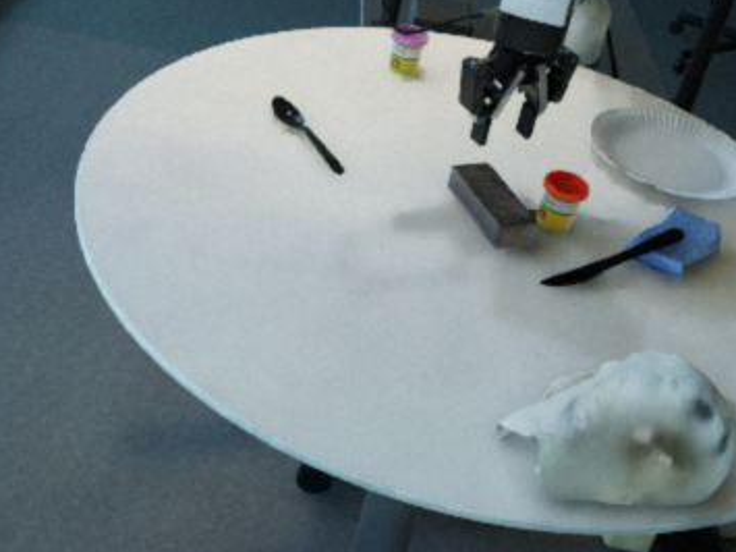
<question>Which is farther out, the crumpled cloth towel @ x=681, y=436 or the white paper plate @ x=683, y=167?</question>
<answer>The white paper plate</answer>
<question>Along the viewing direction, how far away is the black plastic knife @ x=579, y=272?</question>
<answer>About 4.1 ft</answer>
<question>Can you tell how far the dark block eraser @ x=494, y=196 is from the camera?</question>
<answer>About 4.3 ft</answer>
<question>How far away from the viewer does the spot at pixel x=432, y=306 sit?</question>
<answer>About 3.9 ft</answer>
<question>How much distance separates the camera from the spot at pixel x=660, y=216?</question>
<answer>About 4.6 ft</answer>
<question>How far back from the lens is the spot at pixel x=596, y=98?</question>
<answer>About 5.3 ft</answer>
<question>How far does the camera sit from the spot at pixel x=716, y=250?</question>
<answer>About 4.4 ft</answer>
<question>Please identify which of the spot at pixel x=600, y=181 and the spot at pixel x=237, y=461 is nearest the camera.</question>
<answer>The spot at pixel x=600, y=181</answer>
